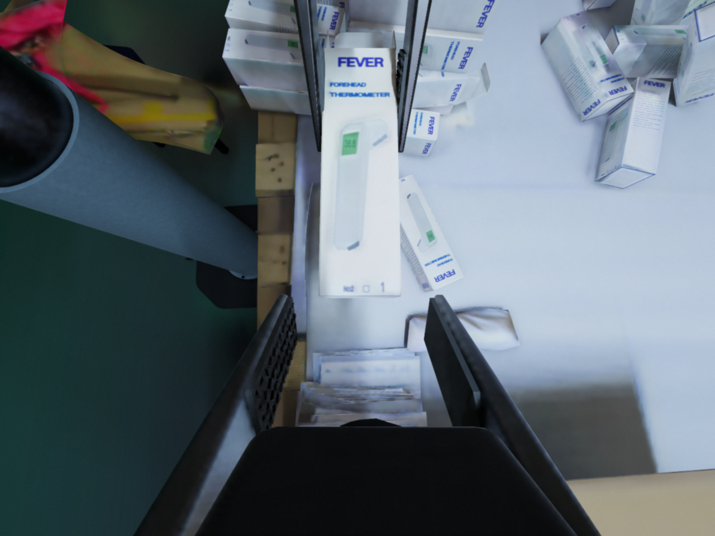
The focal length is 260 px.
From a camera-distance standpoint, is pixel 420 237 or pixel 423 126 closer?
pixel 420 237

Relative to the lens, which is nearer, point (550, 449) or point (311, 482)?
point (311, 482)

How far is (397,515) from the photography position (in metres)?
0.01

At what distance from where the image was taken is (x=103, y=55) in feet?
2.22

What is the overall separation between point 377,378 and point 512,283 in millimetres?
238

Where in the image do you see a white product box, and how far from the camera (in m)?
(435,263), 0.334 m

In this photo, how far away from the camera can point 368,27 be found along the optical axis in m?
0.29

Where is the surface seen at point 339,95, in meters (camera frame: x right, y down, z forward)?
(-0.011, -0.105, 0.157)

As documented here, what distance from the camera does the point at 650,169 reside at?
36.0cm

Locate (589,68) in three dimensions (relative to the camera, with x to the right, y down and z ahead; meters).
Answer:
(0.348, -0.299, 0.388)

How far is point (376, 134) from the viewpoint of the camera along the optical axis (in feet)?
0.50

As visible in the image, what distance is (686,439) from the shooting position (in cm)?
34.6

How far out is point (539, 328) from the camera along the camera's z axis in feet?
1.21

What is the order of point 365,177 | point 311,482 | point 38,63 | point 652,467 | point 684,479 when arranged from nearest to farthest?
point 311,482 → point 365,177 → point 684,479 → point 652,467 → point 38,63

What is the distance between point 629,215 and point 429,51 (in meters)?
0.39

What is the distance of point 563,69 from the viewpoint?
42.2 centimetres

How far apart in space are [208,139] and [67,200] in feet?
1.25

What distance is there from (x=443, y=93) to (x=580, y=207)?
272 mm
